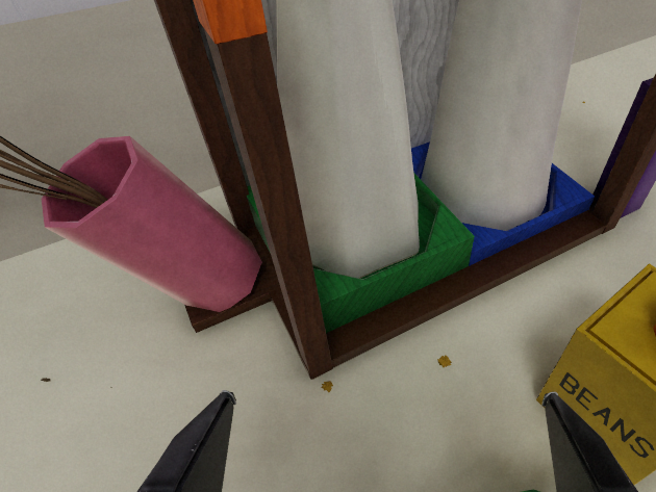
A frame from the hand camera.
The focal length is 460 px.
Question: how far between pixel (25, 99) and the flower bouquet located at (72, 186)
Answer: 11.8 inches

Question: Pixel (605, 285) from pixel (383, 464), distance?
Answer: 6.5 inches

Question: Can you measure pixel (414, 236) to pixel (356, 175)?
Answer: 2.3 inches

